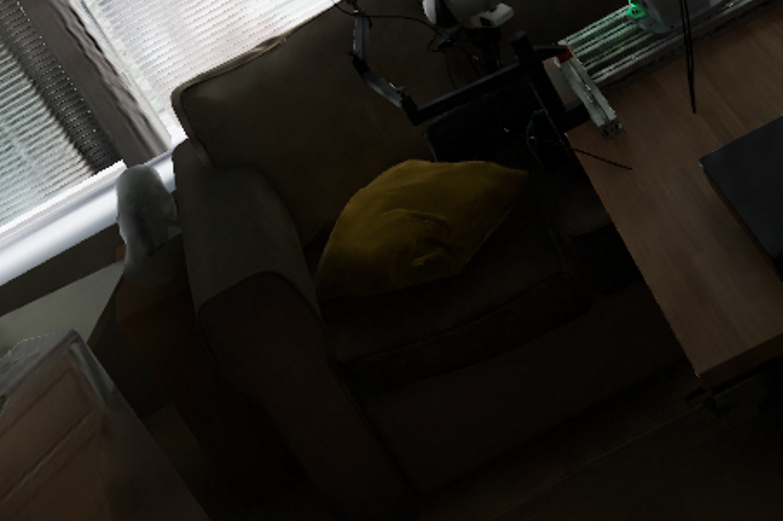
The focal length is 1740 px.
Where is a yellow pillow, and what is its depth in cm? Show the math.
Location: (392, 231)
Endpoints: (325, 244), (519, 194)
Apparent span = √((519 - 325)² + (244 - 194)²) = 200 px
Physical span ≈ 44.3 cm
Distance from the camera = focal length · physical span / apparent span = 1740 · 44.3 / 200 = 385.4 cm
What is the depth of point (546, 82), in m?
3.154
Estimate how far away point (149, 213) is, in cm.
418.1
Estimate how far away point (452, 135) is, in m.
4.019
